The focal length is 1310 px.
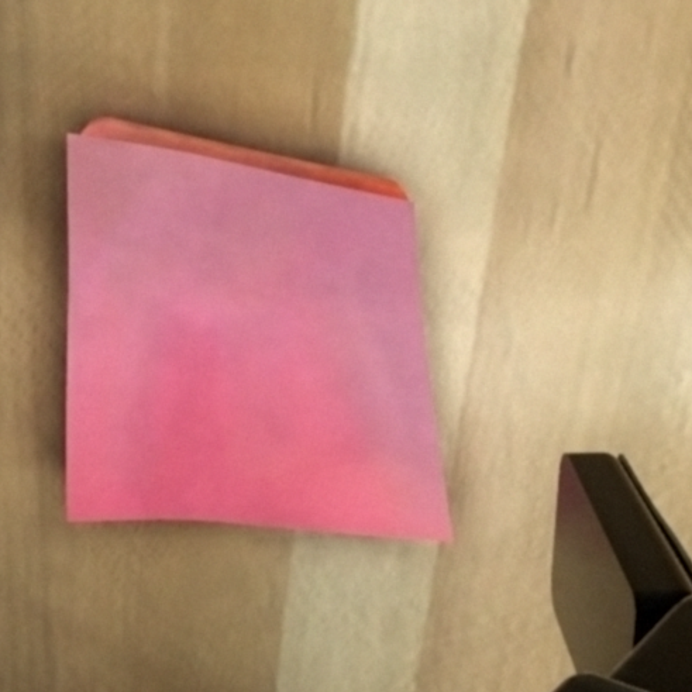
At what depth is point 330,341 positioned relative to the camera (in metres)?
0.212

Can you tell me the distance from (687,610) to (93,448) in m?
0.118

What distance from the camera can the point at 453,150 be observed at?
0.208 m

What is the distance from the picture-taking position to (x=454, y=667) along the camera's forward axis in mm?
245

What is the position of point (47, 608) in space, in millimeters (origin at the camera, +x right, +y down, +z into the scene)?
(-55, 48, 236)

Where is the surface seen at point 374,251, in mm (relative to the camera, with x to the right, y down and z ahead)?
(4, -15, 204)

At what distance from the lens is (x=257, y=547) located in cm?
23.3

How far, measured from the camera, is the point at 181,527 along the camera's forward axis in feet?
0.759

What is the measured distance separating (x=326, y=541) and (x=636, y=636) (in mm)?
111

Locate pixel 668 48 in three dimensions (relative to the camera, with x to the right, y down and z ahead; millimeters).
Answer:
(50, -46, 204)

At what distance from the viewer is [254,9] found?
199 millimetres

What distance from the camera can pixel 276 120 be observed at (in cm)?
20.5

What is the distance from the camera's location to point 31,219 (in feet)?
0.686

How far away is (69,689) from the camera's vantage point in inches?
9.58
